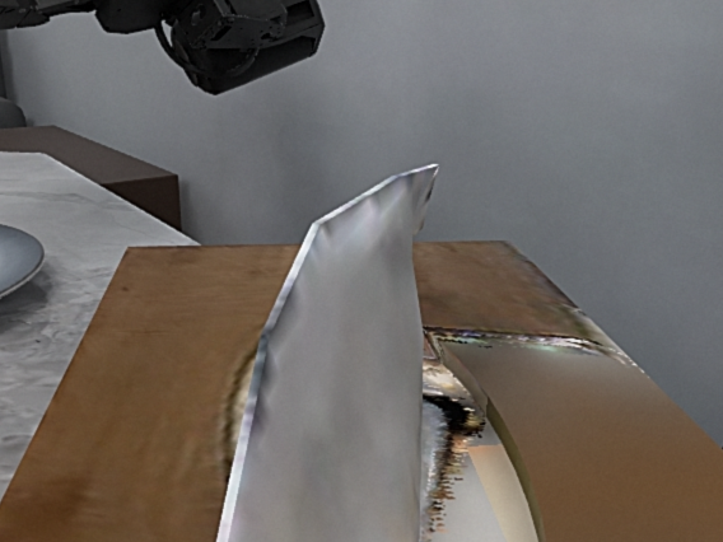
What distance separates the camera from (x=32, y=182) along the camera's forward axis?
66.6 centimetres

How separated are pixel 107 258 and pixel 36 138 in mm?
1395

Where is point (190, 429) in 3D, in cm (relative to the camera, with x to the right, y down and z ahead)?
(-3.0, 2.8, 13.7)

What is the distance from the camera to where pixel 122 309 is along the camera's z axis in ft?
0.613

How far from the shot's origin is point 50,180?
0.676 m

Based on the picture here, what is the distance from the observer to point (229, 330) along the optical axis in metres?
0.177

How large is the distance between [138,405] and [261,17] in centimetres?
55.2

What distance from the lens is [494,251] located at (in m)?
0.235

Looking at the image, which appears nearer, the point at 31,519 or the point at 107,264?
the point at 31,519

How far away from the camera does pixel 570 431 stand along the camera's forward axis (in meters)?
0.136

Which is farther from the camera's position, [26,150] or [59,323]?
[26,150]

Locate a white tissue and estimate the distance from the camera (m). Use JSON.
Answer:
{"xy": [301, 465], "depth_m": 0.092}

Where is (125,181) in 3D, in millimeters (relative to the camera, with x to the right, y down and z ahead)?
(-418, -160, 1388)

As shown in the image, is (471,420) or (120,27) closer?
(471,420)

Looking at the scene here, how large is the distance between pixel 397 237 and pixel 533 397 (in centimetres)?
4.4

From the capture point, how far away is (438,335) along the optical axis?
0.575 ft

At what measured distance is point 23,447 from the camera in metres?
0.291

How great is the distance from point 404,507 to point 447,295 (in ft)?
0.299
